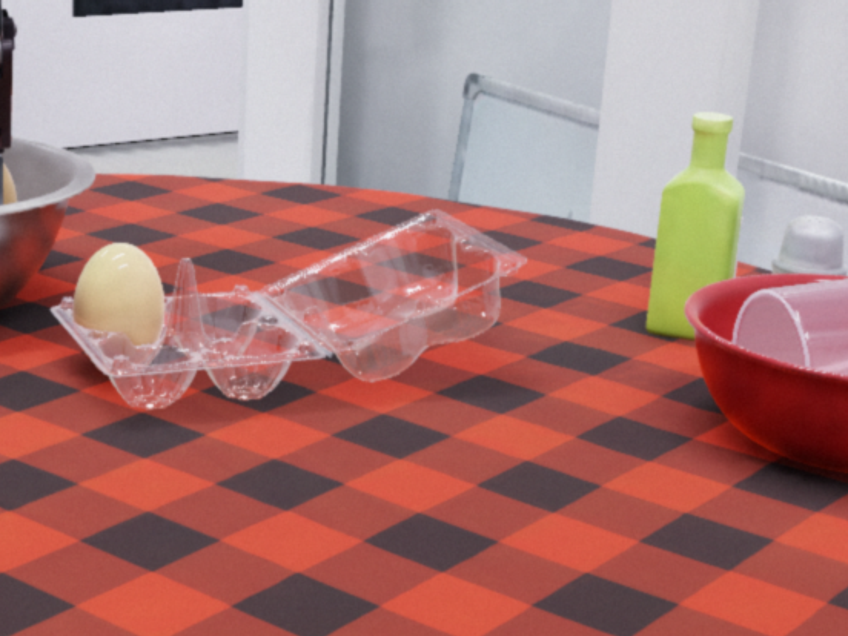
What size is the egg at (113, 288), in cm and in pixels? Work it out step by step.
Actual size: about 4.2 cm
Edges: (80, 276), (164, 306)
Size in the image = sqrt((164 - 80)^2 + (306 - 276)^2) = 89 px
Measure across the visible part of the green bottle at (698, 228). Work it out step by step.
Actual size: about 12.1 cm
Edges: (683, 339), (714, 112)
Size in the image = sqrt((714 - 683)^2 + (339 - 112)^2) = 229 px
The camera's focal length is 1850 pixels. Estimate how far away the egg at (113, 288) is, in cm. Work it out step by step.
Depth = focal length * actual size / size in the image = 1850 * 4.2 / 89 = 87.3 cm
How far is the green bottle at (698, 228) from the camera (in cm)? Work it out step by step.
Depth = focal length * actual size / size in the image = 1850 * 12.1 / 229 = 97.8 cm
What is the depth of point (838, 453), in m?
0.804
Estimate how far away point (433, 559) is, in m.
0.724
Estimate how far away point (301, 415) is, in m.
0.866
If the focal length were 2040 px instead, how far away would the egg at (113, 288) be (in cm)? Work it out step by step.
Depth = focal length * actual size / size in the image = 2040 * 4.2 / 89 = 96.3 cm
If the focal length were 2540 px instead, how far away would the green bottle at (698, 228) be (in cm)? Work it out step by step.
Depth = focal length * actual size / size in the image = 2540 * 12.1 / 229 = 134.2 cm
